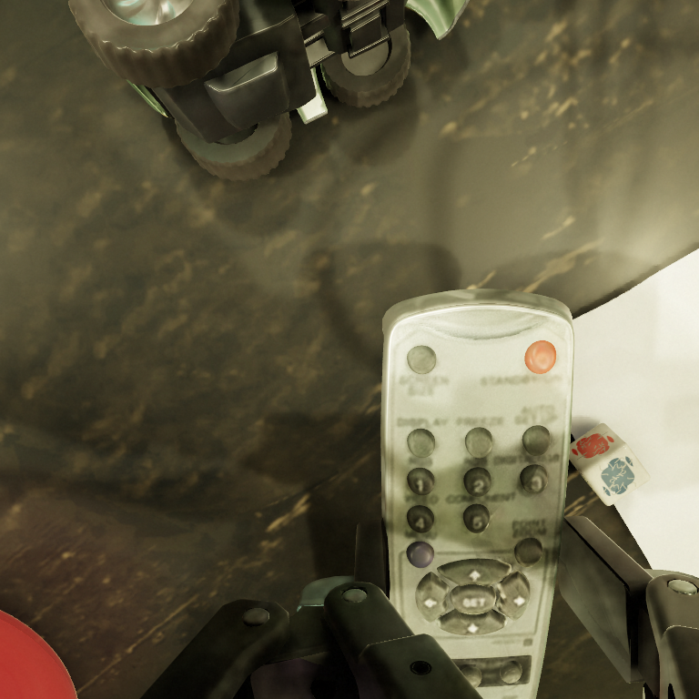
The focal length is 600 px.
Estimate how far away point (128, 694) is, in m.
0.225
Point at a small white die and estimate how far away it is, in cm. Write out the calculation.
Position in the image: (621, 464)
Edges: (585, 480), (629, 447)
Size in pixels = sqrt((629 - 585)**2 + (480 - 447)**2) = 55 px
Actual size ~ 1.6 cm
Distance = focal length * actual size / size in pixels = 600 * 1.6 / 55 = 17.5 cm
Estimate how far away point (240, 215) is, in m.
0.174
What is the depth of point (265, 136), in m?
0.152
